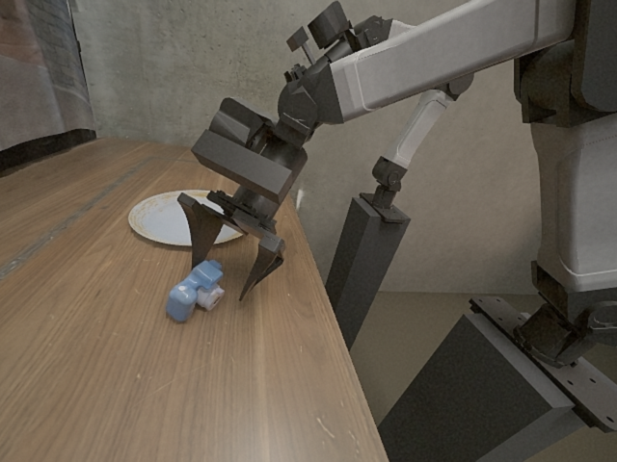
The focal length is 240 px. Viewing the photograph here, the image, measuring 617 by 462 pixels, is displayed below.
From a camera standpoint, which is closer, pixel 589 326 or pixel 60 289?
pixel 60 289

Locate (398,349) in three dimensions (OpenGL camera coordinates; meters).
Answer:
(0.485, -0.671, -1.393)

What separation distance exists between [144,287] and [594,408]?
23.35 inches

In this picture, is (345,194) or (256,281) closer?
(256,281)

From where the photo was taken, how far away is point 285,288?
1.271 ft

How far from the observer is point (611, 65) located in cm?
20.3

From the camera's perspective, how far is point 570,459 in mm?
1116

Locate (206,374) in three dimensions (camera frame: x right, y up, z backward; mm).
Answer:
(-113, -156, -247)

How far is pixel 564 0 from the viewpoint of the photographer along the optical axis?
0.648 ft

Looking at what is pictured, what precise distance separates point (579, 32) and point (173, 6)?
1.11 meters

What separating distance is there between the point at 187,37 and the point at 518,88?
1.05 m

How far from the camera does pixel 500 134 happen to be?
134.0cm

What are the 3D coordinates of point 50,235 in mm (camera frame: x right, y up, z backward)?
(-453, -8, -370)

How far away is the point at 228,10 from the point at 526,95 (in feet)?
3.32

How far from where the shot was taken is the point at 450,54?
0.741 feet

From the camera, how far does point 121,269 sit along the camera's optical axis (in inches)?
13.52

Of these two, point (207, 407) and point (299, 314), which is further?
point (299, 314)

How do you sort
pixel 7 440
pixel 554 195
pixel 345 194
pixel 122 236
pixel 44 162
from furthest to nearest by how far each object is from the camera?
pixel 345 194, pixel 44 162, pixel 122 236, pixel 554 195, pixel 7 440

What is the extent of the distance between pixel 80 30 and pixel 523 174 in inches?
86.42

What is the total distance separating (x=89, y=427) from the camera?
18.7 cm

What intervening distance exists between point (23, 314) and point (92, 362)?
4.78 inches

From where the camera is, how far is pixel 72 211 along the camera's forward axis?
442mm

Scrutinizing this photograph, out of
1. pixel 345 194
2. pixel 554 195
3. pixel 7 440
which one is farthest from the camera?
pixel 345 194
